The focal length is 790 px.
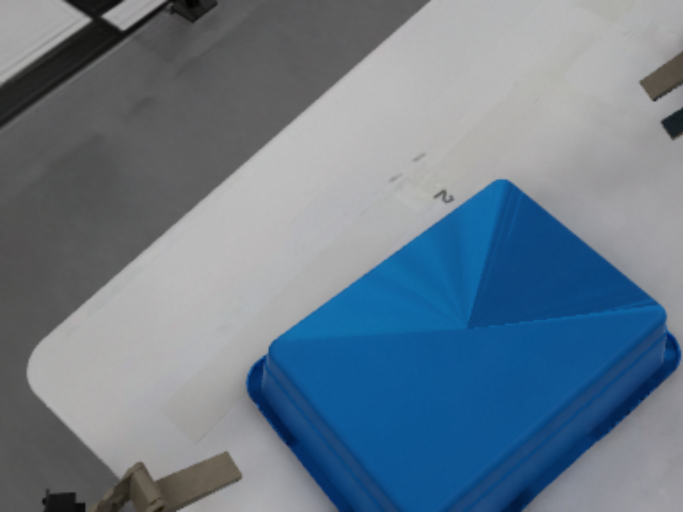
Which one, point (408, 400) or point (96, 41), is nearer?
point (408, 400)

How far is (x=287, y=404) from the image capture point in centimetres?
65.0

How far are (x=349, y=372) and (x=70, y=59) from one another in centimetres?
171.0

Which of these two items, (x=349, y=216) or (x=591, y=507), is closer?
(x=591, y=507)

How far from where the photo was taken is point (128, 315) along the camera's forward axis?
0.75 meters

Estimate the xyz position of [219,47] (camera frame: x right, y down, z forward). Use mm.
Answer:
(-316, -542, 2037)

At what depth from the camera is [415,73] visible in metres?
0.90

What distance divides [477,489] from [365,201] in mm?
333

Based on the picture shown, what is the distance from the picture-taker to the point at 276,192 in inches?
32.35

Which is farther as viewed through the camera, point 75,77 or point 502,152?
point 75,77

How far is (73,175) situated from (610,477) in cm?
150.9

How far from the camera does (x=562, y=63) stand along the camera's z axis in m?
0.90

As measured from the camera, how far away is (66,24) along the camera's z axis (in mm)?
2127

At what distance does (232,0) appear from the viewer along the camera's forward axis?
83.97 inches

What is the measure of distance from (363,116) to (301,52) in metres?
1.20

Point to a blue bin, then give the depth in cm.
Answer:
(477, 296), 64.9 cm

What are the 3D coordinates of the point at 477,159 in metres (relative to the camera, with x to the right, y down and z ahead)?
(0.143, -0.102, 0.828)

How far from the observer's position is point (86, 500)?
4.646ft
